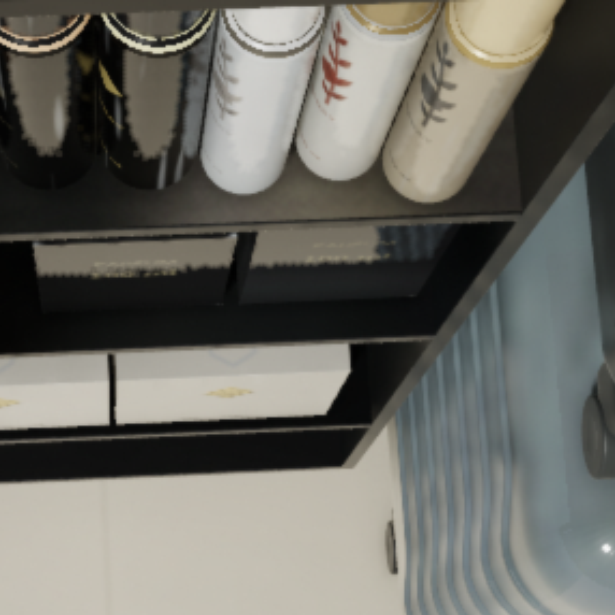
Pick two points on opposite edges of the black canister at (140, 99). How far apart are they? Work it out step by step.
Actual span ≈ 4.6 cm
Edge pixels: (98, 99), (204, 99)
Apparent span = 204 − 98 = 106 px
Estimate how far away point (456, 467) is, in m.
1.330
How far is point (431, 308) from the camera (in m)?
1.181
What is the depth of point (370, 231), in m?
1.032
